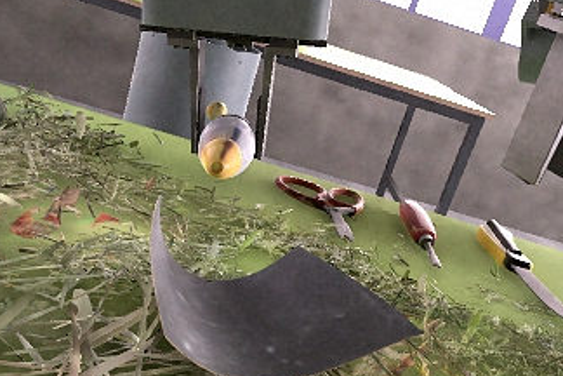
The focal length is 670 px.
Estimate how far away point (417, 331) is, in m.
0.317
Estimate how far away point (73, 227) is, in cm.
42.5
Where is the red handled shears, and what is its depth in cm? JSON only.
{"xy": [343, 208], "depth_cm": 62.9}
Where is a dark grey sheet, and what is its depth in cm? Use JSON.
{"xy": [292, 315], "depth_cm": 34.6}
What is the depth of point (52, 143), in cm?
48.6
